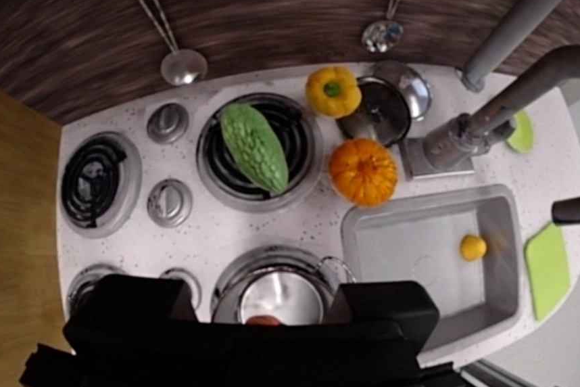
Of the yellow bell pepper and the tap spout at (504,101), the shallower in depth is the tap spout.
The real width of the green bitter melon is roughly 4.0 cm.
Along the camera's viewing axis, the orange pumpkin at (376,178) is 21.1 cm out.
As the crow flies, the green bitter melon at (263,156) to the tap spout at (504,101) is 19.2 cm.
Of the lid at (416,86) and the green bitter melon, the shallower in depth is the green bitter melon.
